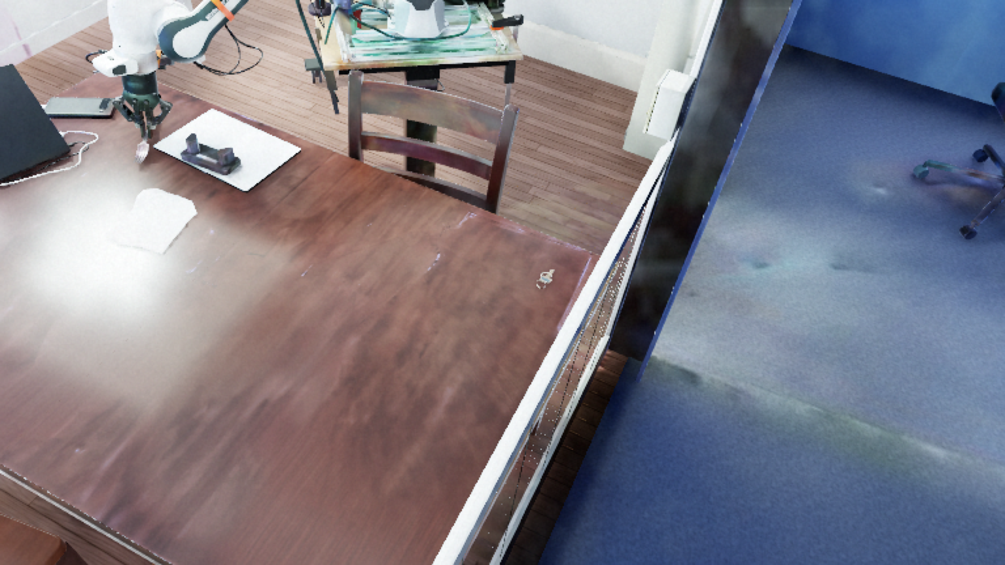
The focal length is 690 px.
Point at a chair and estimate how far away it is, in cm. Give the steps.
Pixel: (478, 123)
Edges: (348, 125), (508, 161)
Apparent size = √((508 - 348)² + (161 - 125)²) = 164 px
Real size ≈ 42.0 cm
Distance = focal length · real size / apparent size = 690 · 42.0 / 164 = 176.7 cm
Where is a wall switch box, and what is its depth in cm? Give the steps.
Pixel: (670, 106)
Edges: (657, 137), (679, 72)
Apparent size = √((679 - 657)² + (137 - 72)²) = 69 px
Real size ≈ 13.2 cm
Distance = focal length · real size / apparent size = 690 · 13.2 / 69 = 132.0 cm
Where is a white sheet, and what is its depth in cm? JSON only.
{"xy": [153, 233], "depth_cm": 152.5}
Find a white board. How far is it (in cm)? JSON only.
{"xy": [221, 152], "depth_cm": 165.0}
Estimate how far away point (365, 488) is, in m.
1.18
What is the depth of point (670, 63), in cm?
279.3
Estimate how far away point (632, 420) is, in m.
2.20
